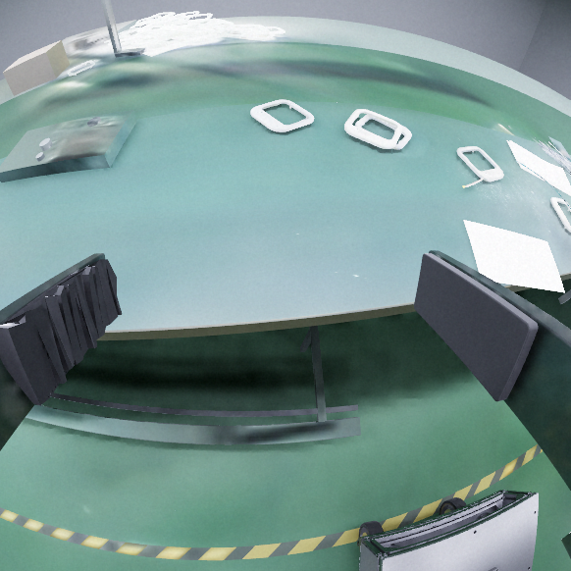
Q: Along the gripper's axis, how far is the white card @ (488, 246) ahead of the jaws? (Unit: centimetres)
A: 25.5 centimetres.
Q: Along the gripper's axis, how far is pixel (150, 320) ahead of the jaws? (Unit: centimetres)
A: 17.8 centimetres.
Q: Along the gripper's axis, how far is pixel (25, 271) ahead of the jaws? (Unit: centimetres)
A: 22.1 centimetres.
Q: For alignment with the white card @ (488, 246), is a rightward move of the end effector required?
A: Yep.
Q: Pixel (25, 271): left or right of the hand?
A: Left.
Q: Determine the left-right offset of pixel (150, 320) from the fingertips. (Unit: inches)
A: Left: 4.6 inches.
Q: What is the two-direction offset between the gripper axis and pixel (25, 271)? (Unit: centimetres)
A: Left: 32.5 centimetres, then down: 7.5 centimetres.
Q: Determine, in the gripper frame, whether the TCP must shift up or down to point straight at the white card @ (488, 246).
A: Down.
